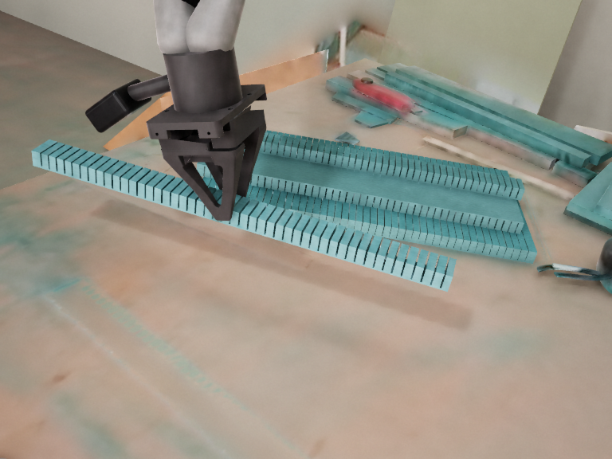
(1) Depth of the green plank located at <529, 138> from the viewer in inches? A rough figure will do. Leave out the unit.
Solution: 40
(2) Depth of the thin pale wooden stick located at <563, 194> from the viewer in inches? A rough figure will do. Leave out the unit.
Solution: 36
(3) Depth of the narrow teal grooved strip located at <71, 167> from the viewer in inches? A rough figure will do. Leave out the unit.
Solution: 23
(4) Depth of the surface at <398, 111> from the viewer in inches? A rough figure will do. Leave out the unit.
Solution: 42
